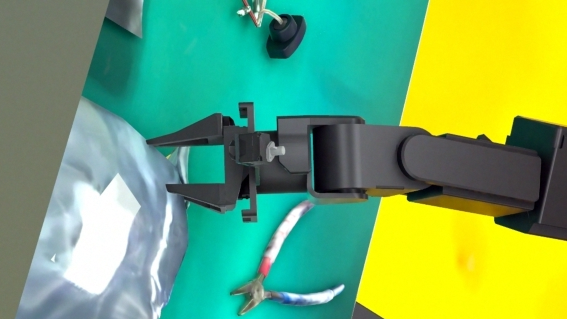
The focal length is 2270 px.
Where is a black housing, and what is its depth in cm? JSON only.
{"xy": [283, 39], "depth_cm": 218.8}
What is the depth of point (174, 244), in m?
2.005
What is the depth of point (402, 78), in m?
2.348
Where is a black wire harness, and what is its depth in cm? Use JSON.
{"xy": [256, 8], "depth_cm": 217.5}
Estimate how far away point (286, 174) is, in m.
2.010
